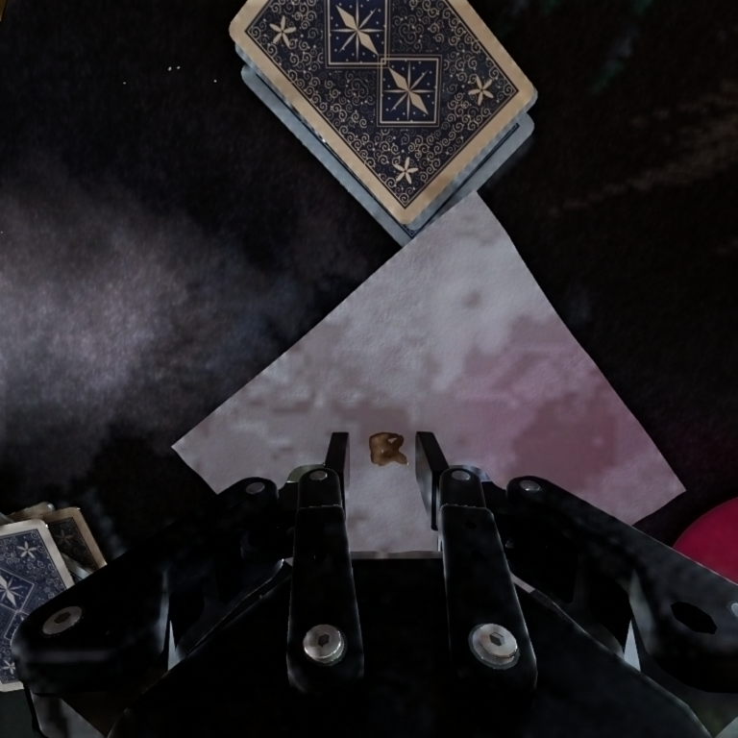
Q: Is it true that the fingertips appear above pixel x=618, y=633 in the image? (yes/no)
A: yes
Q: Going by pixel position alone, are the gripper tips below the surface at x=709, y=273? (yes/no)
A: yes
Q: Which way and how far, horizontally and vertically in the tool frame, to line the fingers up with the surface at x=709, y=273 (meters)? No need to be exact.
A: 0.13 right, then 0.07 up
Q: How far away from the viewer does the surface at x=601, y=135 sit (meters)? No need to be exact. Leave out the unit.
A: 0.14
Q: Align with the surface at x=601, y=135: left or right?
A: right
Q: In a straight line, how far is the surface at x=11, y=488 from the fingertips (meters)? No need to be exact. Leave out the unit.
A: 0.18
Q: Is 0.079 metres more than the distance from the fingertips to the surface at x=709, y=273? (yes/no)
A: no
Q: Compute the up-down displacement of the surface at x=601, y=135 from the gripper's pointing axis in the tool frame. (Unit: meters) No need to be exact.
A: 0.12 up
